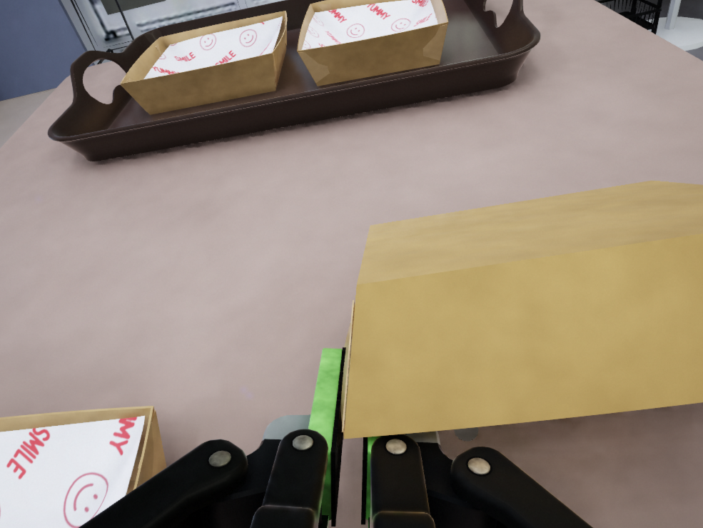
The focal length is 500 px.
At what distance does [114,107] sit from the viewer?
1.606ft

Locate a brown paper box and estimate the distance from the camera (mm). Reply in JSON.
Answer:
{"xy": [463, 304], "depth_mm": 117}

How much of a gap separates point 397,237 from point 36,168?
400 millimetres

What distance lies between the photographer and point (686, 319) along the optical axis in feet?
0.365

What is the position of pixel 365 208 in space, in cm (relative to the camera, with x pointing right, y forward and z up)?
(0.9, 30.1, 3.4)

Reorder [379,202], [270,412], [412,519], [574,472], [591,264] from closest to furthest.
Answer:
[412,519] → [591,264] → [574,472] → [270,412] → [379,202]

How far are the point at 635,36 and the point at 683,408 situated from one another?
1.156 ft

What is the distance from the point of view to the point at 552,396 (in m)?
0.113

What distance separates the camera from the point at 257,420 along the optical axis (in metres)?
0.205

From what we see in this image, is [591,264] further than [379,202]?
No

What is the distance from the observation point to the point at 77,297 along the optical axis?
0.290m

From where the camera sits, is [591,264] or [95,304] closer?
[591,264]

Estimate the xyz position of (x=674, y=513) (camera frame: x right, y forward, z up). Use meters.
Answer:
(0.099, 0.152, -0.077)

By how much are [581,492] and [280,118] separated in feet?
1.066

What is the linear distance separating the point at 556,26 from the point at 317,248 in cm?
34.2

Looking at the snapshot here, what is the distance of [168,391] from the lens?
0.738ft

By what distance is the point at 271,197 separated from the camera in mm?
331

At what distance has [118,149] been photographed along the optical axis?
0.409 m
